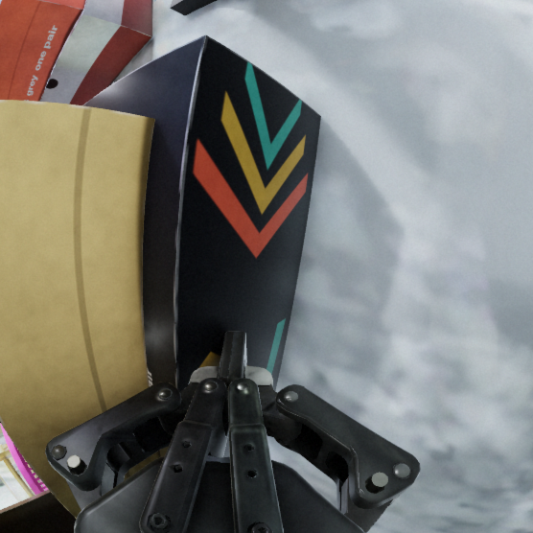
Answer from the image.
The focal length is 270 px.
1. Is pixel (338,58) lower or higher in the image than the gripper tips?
higher
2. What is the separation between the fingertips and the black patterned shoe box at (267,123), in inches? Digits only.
4.6
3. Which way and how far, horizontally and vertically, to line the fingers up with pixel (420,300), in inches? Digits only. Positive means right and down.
4.6, -0.7
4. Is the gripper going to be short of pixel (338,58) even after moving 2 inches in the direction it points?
yes
